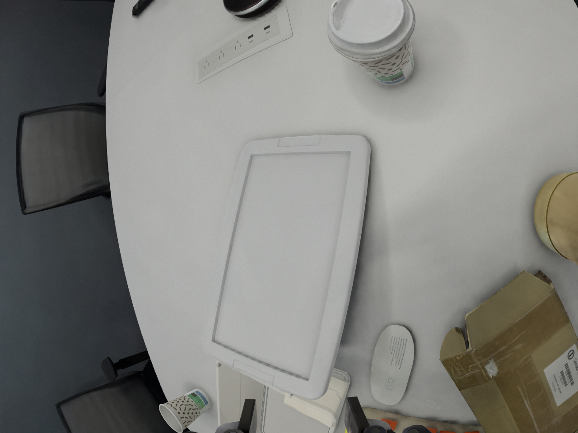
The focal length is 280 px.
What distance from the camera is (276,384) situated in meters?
0.311

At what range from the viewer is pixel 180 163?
0.545m

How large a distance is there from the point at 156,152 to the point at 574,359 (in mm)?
824

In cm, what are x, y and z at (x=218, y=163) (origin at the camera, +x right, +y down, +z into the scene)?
(-12.6, -9.5, 48.8)

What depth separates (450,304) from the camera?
31.0 cm

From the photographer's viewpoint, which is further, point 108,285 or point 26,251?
point 108,285

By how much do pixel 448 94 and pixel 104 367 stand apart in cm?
156.6

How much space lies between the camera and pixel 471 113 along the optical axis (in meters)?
0.276

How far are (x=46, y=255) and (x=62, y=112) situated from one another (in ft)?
2.733

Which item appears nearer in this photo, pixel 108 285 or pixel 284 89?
pixel 284 89

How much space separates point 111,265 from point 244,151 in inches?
63.56

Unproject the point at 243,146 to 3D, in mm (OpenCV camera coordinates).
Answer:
(-75, -115, 455)

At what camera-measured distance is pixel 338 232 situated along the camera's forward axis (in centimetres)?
32.5

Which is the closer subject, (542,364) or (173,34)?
(542,364)

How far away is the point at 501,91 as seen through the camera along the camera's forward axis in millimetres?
251

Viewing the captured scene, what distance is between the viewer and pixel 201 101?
50.0cm

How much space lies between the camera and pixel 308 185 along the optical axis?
0.366 m

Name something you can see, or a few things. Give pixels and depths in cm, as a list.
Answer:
- paper cup (182, 406): 53.1 cm
- white bin lid (292, 325): 32.8 cm
- coffee cup (398, 68): 26.4 cm
